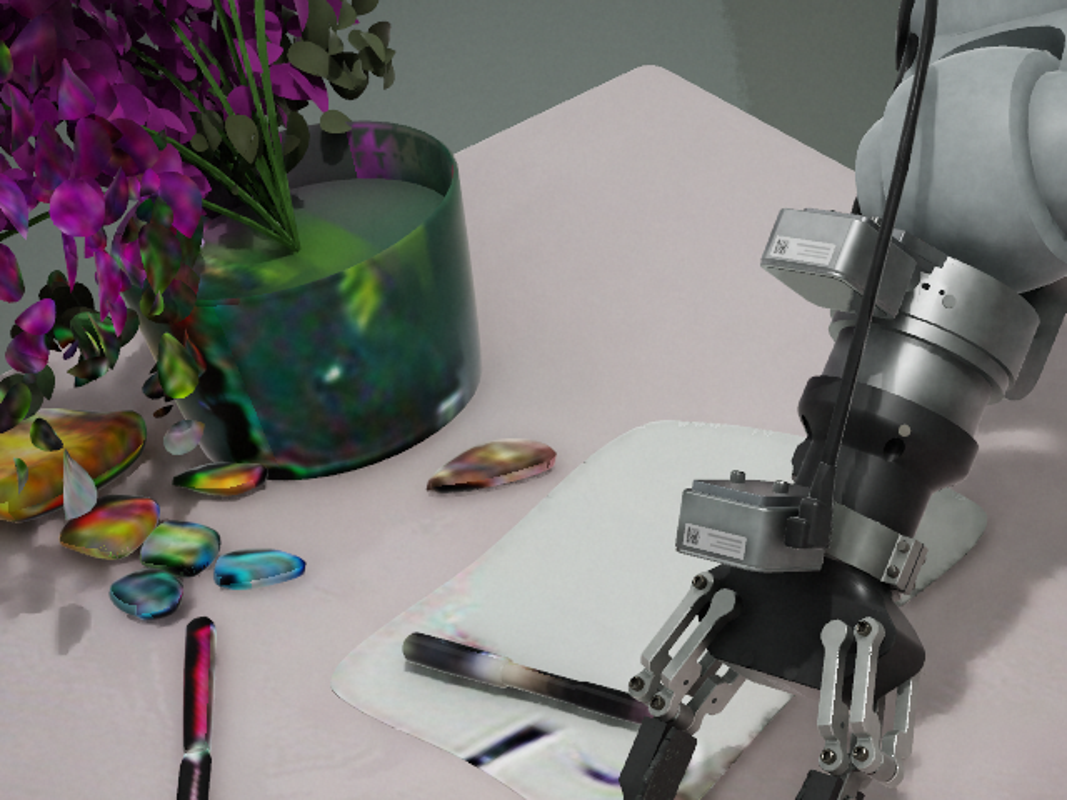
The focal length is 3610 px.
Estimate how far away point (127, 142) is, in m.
1.577
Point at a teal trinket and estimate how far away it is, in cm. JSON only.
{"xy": [134, 599], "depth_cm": 161.9}
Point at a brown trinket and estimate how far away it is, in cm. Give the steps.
Location: (500, 455)
Edge pixels: (428, 479), (552, 448)
Apparent size = √((552 - 428)² + (479 - 448)²) = 128 px
Actual size ≈ 5.9 cm
Distance = focal length · actual size / apparent size = 3610 · 5.9 / 128 = 166.4 cm
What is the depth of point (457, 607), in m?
1.564
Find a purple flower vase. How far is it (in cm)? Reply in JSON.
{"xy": [354, 280], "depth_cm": 162.6}
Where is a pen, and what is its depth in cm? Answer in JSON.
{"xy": [525, 682], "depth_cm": 148.7}
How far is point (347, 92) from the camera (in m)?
1.775
